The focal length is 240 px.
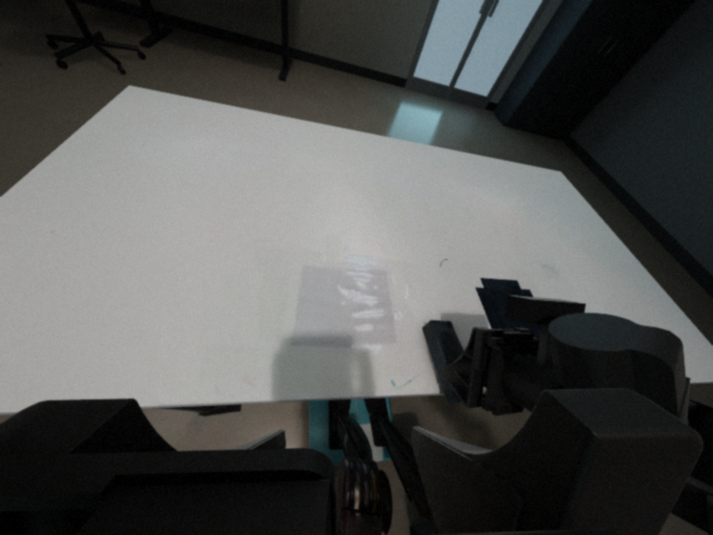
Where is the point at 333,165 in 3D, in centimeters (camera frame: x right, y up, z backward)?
(-6.3, 28.0, -65.4)

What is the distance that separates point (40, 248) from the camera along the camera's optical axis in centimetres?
36.9

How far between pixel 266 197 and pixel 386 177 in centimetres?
33.6

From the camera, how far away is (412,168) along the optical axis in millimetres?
735

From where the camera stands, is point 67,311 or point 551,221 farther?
point 551,221

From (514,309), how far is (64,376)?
53.8 centimetres

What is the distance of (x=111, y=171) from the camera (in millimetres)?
480

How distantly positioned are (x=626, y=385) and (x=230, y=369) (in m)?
0.412

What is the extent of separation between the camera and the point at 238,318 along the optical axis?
1.233 ft

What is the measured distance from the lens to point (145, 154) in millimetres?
525

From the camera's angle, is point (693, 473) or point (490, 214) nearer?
point (693, 473)

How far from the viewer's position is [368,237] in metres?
0.534

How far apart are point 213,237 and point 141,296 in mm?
144

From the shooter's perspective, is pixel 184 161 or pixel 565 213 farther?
pixel 565 213

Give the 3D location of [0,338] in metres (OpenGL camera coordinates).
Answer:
(-0.449, -0.090, -0.299)

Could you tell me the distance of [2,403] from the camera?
10.57 inches

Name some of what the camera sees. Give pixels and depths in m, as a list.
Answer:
- black rectangular box [440, 347]: 0.385 m

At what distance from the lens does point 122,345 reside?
0.323m
